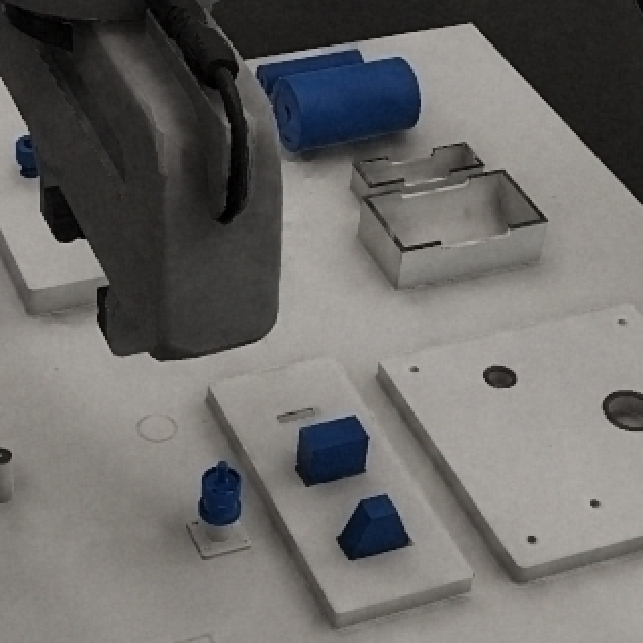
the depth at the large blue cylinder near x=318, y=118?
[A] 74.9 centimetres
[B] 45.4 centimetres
A
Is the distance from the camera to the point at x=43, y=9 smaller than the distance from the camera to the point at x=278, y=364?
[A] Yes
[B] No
A
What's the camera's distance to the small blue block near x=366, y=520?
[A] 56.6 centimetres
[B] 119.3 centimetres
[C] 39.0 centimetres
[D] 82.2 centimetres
A
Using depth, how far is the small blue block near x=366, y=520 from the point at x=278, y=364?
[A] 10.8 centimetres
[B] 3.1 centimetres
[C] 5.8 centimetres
A
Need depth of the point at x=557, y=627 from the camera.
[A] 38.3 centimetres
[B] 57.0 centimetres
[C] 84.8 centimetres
B
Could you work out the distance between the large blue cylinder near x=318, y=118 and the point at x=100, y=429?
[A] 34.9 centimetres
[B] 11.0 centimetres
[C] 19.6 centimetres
C
